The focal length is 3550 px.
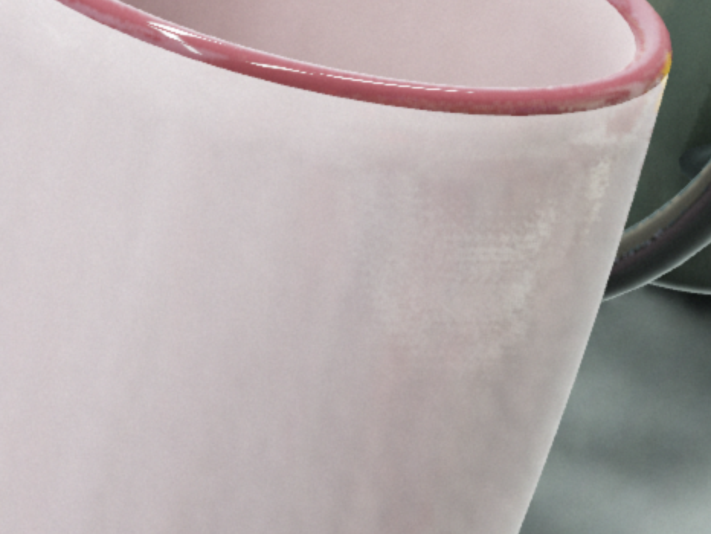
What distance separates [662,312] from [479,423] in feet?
0.612

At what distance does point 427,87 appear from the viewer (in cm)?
34.6

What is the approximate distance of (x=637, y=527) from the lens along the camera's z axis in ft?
1.566

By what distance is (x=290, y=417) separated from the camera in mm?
358

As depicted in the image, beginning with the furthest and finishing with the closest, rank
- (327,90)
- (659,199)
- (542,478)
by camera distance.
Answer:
(659,199) → (542,478) → (327,90)

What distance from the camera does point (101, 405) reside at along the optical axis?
361 millimetres

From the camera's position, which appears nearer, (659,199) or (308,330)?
(308,330)

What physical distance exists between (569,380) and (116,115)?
0.063 m

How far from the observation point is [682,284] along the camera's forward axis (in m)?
0.558

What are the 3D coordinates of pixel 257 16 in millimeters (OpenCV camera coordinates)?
(-12, -29, 416)

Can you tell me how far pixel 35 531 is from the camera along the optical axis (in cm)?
37.1

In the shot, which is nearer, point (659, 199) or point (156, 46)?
point (156, 46)

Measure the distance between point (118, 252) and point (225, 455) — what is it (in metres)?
0.024

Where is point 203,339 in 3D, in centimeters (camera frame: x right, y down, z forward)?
(-1.5, 0.7, 35.5)

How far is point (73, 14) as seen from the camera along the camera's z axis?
351mm

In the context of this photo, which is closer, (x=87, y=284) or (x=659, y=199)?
(x=87, y=284)

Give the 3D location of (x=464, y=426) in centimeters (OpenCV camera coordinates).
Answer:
(1.1, 1.6, 36.7)

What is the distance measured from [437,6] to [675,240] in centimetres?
6.1

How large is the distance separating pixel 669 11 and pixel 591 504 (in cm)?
8.6

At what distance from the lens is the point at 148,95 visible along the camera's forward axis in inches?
13.69

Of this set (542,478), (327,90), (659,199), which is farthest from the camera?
(659,199)

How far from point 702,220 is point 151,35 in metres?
0.127

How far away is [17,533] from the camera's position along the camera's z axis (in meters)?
0.372
